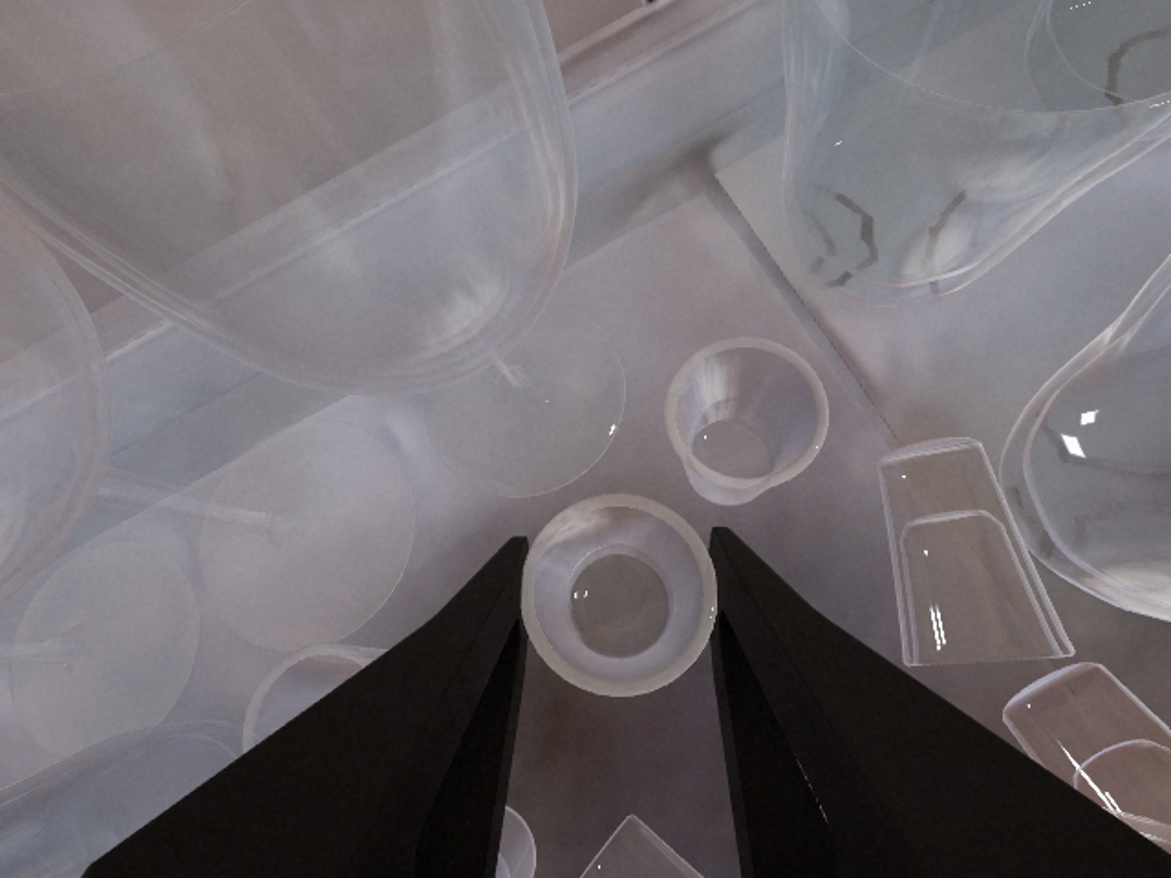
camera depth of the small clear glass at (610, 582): 13.8 centimeters.
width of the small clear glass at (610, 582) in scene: 3.3 centimeters.
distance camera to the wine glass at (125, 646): 18.5 centimeters.
